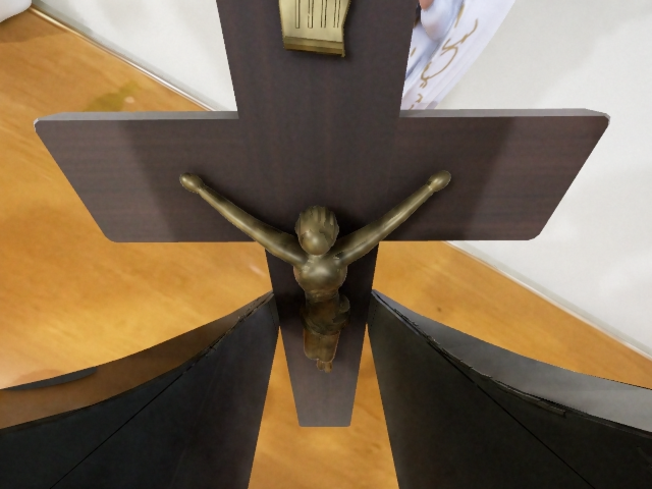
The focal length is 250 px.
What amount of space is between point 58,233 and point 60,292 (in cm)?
5.8

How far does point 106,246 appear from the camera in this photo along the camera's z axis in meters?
0.245

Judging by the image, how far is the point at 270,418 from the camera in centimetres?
22.9

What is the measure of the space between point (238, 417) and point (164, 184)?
0.206ft

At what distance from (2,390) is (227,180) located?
0.172ft

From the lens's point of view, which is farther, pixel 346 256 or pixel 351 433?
pixel 351 433

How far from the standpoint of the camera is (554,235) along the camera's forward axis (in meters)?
0.255

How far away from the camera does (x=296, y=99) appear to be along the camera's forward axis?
0.183ft

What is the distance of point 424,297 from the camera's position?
0.967 feet

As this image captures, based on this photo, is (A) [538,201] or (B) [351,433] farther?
(B) [351,433]

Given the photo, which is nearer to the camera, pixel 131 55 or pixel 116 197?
pixel 116 197

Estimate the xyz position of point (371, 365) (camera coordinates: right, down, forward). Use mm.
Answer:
(47, 125, 260)

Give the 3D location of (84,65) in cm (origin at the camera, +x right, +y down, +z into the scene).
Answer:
(-28.7, -21.2, 29.8)

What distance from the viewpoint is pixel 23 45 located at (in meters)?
0.291

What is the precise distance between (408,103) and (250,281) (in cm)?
21.1

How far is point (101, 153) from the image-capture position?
6.3cm

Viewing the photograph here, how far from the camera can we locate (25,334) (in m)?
0.213
